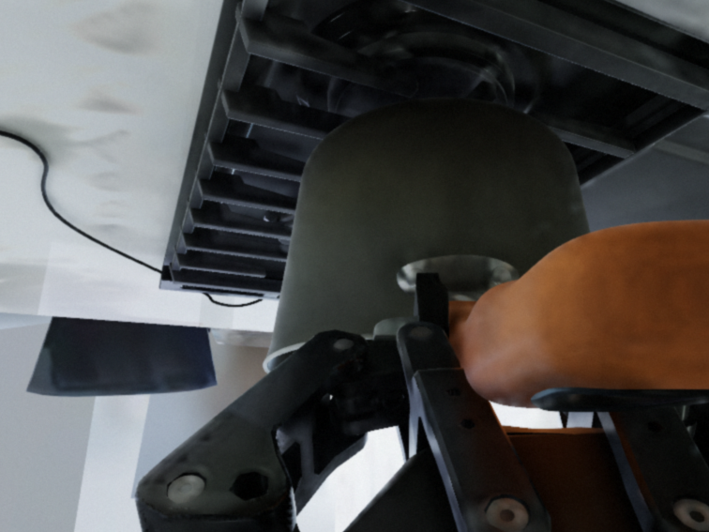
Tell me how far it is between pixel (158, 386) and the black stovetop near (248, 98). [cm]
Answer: 91.0 cm
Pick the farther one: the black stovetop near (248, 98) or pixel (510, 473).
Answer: the black stovetop near (248, 98)
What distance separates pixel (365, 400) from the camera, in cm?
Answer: 12.4 cm
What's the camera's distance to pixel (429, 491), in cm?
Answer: 8.5 cm
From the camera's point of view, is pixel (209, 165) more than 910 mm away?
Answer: nope
